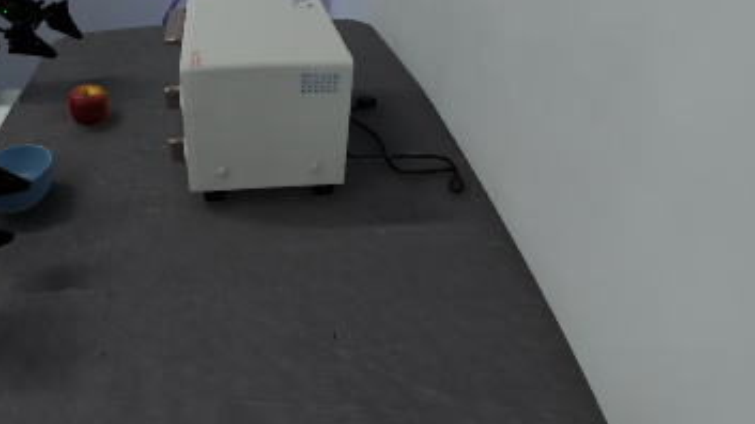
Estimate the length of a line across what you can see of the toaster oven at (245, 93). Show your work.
Real span ≈ 22.2 cm
Edges: (165, 93), (350, 93)
Apparent span = 350 - 165 = 185 px
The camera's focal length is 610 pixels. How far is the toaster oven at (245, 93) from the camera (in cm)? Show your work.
Depth = focal length · real span / apparent span = 610 · 22.2 / 185 = 73.2 cm
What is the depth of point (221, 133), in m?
0.714
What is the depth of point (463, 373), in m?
0.610
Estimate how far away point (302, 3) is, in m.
0.832
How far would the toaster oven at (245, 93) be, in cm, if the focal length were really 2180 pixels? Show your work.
Depth = focal length · real span / apparent span = 2180 · 22.2 / 185 = 261.6 cm
